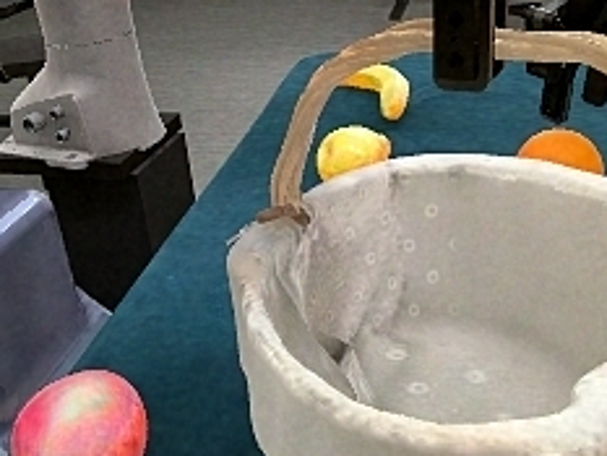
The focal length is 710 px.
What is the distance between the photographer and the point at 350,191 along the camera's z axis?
40.8cm

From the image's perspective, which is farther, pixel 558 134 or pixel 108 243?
pixel 108 243

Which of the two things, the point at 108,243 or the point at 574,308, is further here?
the point at 108,243

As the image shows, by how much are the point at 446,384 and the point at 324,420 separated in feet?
0.561

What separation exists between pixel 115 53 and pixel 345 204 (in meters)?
0.518

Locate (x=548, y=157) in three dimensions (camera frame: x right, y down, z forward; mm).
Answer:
(210, -62, 629)

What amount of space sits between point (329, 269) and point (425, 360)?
0.269ft

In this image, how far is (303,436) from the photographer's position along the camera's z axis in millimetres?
271

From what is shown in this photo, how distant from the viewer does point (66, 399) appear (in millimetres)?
390

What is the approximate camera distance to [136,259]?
2.987 ft

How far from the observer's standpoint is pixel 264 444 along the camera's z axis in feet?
0.996

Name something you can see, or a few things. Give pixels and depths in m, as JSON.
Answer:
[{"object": "pink peach", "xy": [79, 454], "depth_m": 0.376}, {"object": "basket", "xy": [579, 360], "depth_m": 0.407}]

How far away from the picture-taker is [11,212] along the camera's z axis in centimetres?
71.6

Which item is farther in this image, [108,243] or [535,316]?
[108,243]

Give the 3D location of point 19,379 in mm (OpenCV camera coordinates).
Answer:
(-298, 158, 721)

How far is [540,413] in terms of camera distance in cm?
38.9

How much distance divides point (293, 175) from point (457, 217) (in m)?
0.119

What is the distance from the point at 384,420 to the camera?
0.247m
